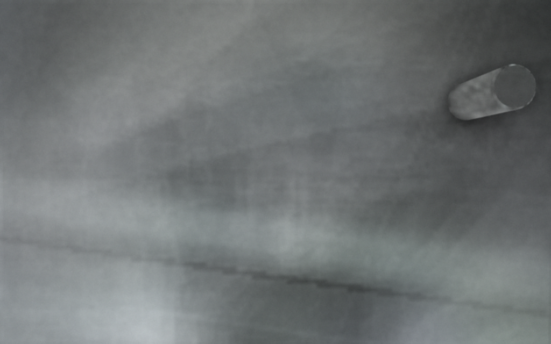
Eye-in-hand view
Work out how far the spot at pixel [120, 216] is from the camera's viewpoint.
It's about 3.8 inches away.

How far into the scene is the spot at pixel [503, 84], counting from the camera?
Depth: 3.1 inches.

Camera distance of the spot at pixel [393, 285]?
Somewhere near 3.9 inches.

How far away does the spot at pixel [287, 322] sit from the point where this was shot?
3.8 inches.

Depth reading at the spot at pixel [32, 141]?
Its depth is about 3.8 inches.

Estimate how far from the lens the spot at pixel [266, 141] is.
I'd say 3.8 inches.

